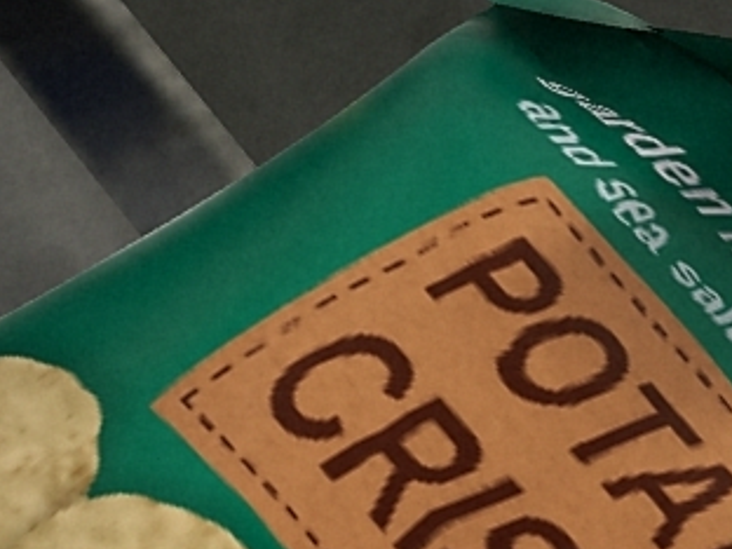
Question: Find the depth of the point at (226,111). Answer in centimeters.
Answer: 82 cm

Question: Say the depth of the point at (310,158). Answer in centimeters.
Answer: 63 cm

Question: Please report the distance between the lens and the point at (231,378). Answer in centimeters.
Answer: 61 cm

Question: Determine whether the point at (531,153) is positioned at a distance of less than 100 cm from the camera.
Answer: yes

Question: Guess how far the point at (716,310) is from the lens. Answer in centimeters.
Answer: 62 cm

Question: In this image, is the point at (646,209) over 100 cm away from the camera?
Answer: no

